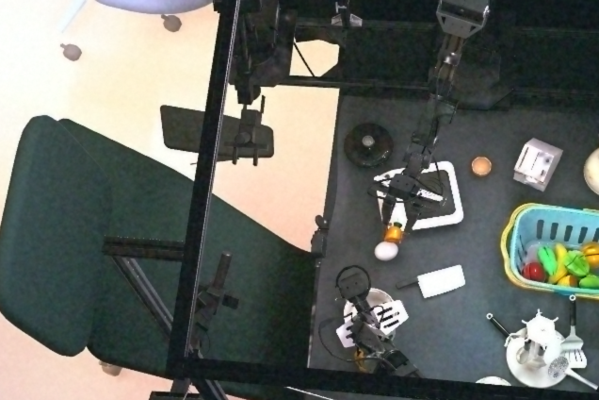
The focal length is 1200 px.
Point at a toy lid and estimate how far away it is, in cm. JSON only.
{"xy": [375, 149], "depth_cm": 282.1}
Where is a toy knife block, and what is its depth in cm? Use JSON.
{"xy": [545, 159], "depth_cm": 264.3}
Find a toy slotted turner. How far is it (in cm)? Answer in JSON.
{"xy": [575, 341], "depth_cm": 257.1}
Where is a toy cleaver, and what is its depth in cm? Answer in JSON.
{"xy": [444, 275], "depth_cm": 269.6}
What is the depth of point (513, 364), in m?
2.599
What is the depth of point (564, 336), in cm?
261.9
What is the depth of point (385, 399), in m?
2.614
